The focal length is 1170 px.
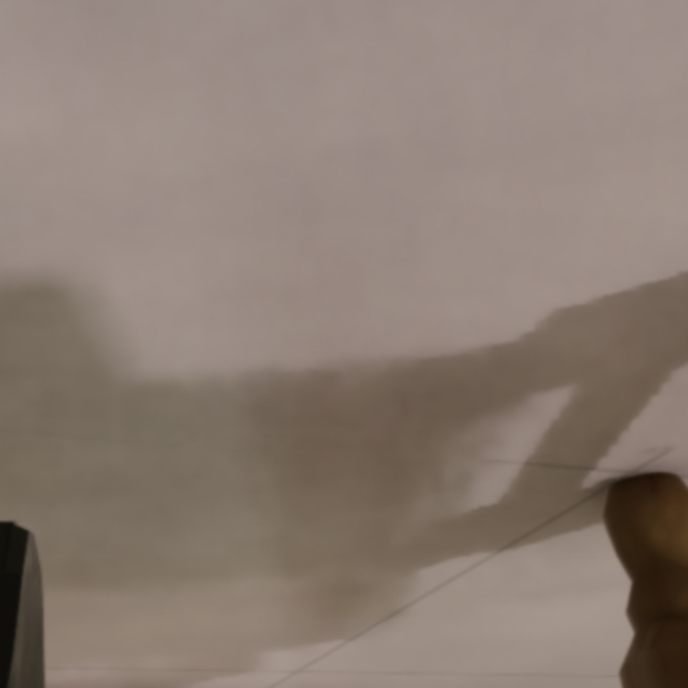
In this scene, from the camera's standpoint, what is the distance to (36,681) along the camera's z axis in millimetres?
116

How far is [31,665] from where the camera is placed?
11.4 cm

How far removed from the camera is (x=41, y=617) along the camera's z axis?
11.8cm

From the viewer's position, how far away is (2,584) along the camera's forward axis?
10.6 cm
